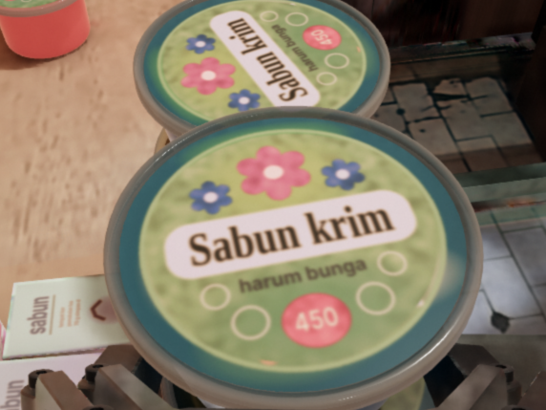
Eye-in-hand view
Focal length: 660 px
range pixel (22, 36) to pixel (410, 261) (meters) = 0.485
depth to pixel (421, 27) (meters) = 1.897
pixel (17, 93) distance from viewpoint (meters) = 0.559
